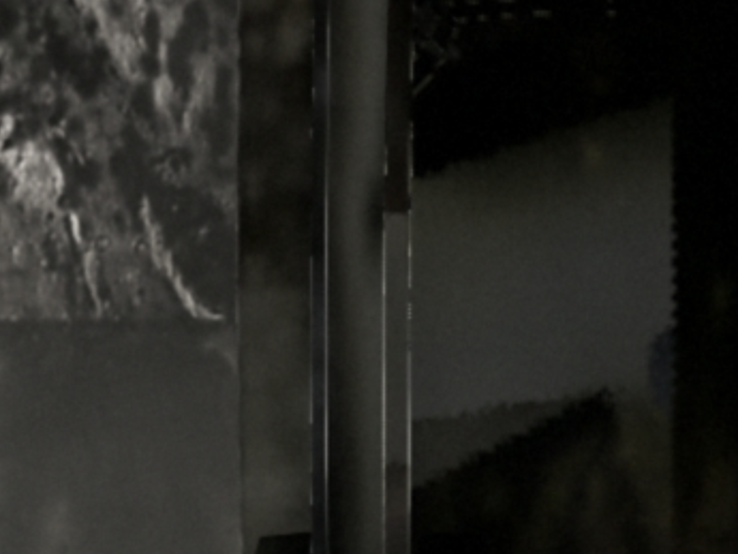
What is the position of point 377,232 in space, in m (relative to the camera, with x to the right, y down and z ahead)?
(0.001, -0.003, 0.121)

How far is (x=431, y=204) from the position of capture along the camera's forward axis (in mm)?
187

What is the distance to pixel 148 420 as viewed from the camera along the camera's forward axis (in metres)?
0.322

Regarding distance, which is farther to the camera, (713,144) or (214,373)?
(214,373)

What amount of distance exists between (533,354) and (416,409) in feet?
0.066

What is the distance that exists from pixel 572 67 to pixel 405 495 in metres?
0.087

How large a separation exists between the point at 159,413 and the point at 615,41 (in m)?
0.153

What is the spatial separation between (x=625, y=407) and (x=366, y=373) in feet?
0.316

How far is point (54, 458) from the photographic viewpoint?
314mm

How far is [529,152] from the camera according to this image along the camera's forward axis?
0.196m

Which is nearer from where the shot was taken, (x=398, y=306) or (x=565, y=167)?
(x=398, y=306)

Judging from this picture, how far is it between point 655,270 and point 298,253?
0.248ft

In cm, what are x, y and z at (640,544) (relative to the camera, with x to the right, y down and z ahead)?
(3.8, 3.7, 21.5)

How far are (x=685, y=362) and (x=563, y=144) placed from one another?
39 millimetres

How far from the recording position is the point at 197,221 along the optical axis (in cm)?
31.2

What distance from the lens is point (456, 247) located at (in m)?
0.190

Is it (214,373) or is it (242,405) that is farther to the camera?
(214,373)

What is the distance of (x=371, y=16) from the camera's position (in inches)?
4.69

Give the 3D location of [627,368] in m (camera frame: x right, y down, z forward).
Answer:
(0.035, 0.012, 0.210)

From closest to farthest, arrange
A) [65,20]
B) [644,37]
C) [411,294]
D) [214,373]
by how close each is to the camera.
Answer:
[411,294] → [644,37] → [65,20] → [214,373]

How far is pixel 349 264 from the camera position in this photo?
12.0 centimetres

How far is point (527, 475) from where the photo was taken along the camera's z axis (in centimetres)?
20.0

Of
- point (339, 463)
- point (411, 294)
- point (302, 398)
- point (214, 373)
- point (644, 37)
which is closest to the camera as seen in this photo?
point (339, 463)
